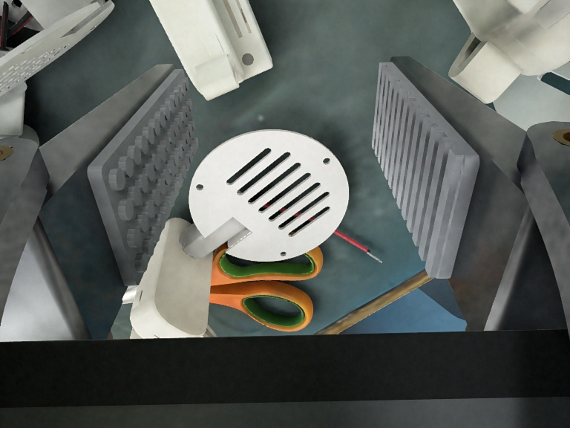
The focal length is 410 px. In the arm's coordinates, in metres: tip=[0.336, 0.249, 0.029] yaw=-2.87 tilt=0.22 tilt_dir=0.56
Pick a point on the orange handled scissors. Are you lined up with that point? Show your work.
Orange handled scissors: at (221, 287)
Going straight down, the gripper lands at: (328, 25)
Offset right in the picture ≈ -0.068 m
Offset up in the picture ≈ -0.171 m
Picture right, in the arm's axes = (cos(yaw), sin(yaw)) = (cos(-2.87), sin(-2.87)) = (-0.963, -0.268)
Picture up, in the arm's axes = (-sin(yaw), cos(yaw)) = (0.268, -0.963)
Move = offset right × picture right + offset up × picture up = -0.068 × (-0.963, -0.268) + (-0.171) × (0.268, -0.963) = (0.020, 0.183) m
New position = tip + move = (0.336, 0.249) + (0.020, 0.183) = (0.356, 0.432) m
Distance to move = √(0.020² + 0.183²) = 0.184 m
Lined up (within 0.02 m)? 0.184 ≥ 0.02, so no
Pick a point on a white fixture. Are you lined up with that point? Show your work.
White fixture: at (228, 218)
Going straight down, the gripper lands at: (328, 25)
Offset right in the picture ≈ -0.047 m
Offset up in the picture ≈ -0.091 m
Picture right, in the arm's axes = (cos(yaw), sin(yaw)) = (cos(-2.87), sin(-2.87)) = (-0.963, -0.268)
Picture up, in the arm's axes = (-sin(yaw), cos(yaw)) = (0.268, -0.963)
Move = offset right × picture right + offset up × picture up = -0.047 × (-0.963, -0.268) + (-0.091) × (0.268, -0.963) = (0.021, 0.100) m
New position = tip + move = (0.336, 0.249) + (0.021, 0.100) = (0.357, 0.349) m
Distance to move = √(0.021² + 0.100²) = 0.102 m
Lined up (within 0.02 m)? 0.102 ≥ 0.02, so no
